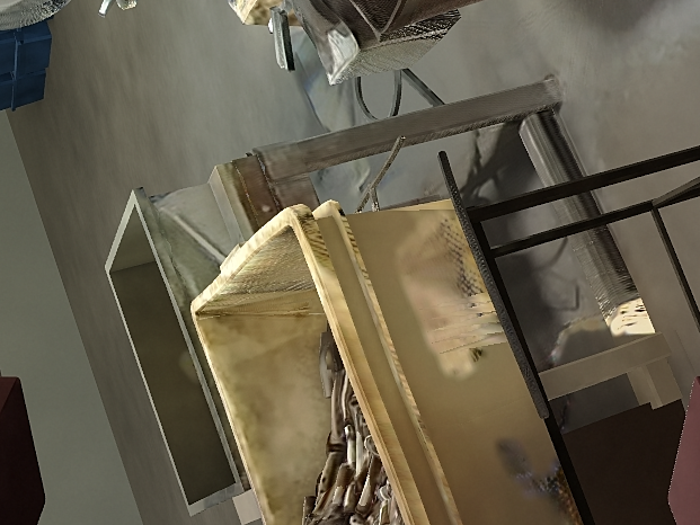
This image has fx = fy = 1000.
Distance of the spot at pixel (577,508) from the lens? Give it in cm. -> 81.4 cm
How far is the spot at pixel (167,332) from me, looking through this camera? Give it in cm. -> 168.0 cm
From where the camera is, is the spot at pixel (186,499) the more distant one compared to the spot at pixel (662,233)? -> yes
Say the depth of the spot at pixel (401,481). Give it in cm. -> 72.8 cm
Estimate the distance from the camera to the spot at pixel (286,42). Give it in cm. -> 95.8 cm
Now find how far the spot at pixel (186,499) is from the spot at pixel (662,233). Give it in cm. -> 84.8 cm
